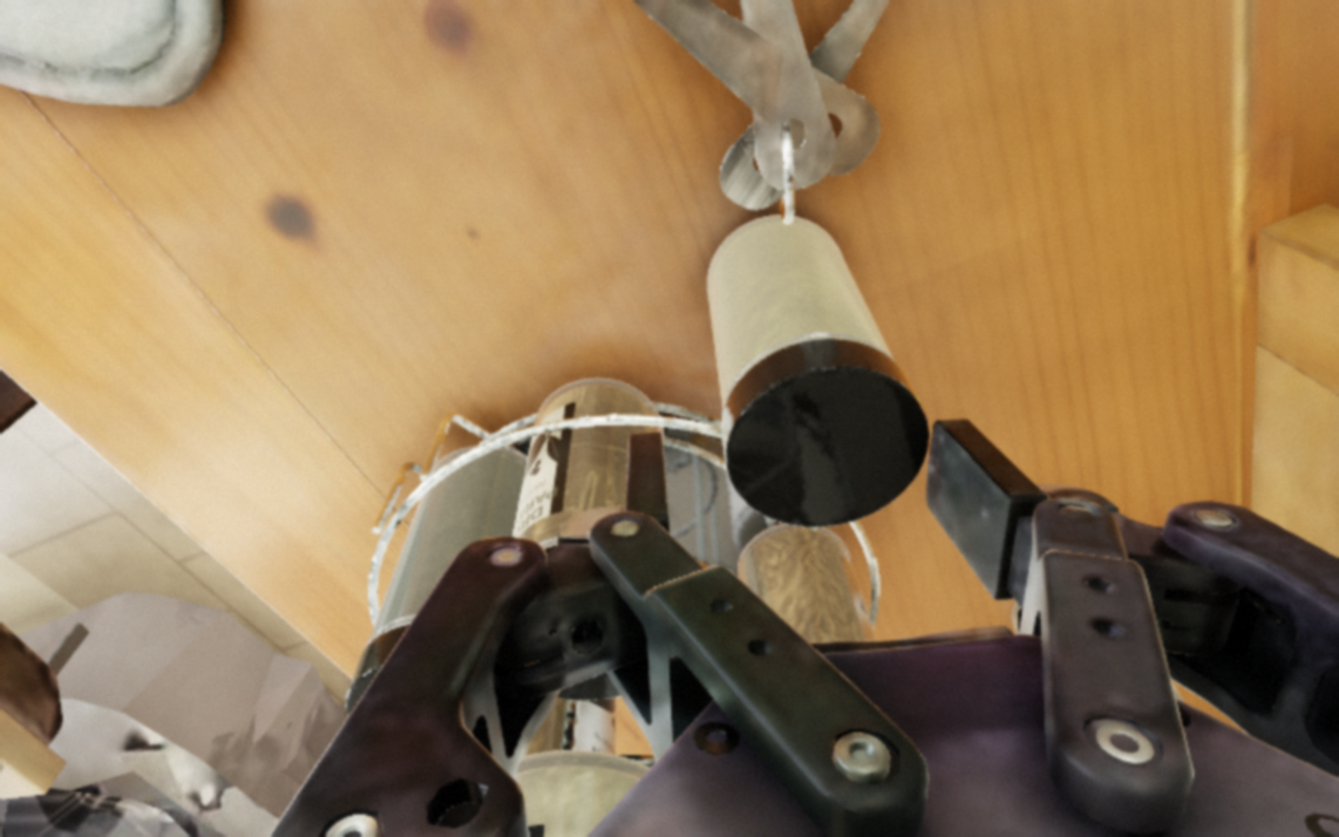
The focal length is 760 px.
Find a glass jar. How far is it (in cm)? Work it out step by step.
Pixel: (780, 267)
Edges: (711, 320), (855, 282)
Apparent size = √((855 - 711)² + (320 - 282)²) = 149 px
Real size ≈ 4.0 cm
Depth = focal length · real size / apparent size = 760 · 4.0 / 149 = 20.4 cm
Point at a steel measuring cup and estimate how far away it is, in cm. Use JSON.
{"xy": [769, 140], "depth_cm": 18.5}
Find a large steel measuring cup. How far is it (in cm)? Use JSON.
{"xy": [708, 23], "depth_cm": 16.7}
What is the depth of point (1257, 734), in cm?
11.0
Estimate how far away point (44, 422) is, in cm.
132.8
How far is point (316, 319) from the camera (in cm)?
24.8
